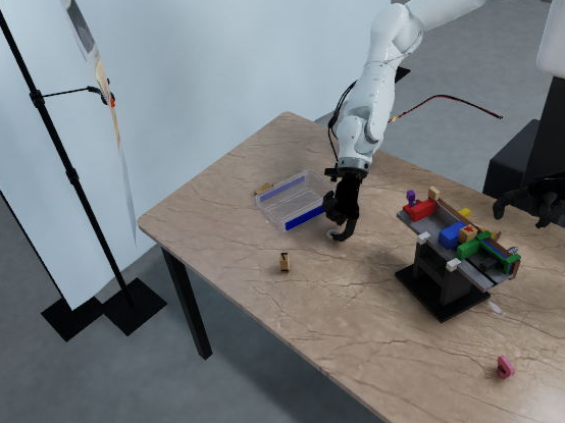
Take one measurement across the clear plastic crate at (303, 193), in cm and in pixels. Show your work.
Real size ≈ 20.8 cm
Opposite edges: (263, 216), (329, 184)
Apparent size = √((329 - 263)² + (216 - 184)²) = 73 px
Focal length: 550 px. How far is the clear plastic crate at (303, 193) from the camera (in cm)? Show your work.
Distance from the camera = focal length · real size / apparent size = 550 · 20.8 / 73 = 156.7 cm
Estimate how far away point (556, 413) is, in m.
1.05
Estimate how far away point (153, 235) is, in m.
1.58
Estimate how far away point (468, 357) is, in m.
1.16
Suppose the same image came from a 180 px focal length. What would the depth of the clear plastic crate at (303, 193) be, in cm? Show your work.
Distance from the camera = focal length · real size / apparent size = 180 · 20.8 / 73 = 51.3 cm
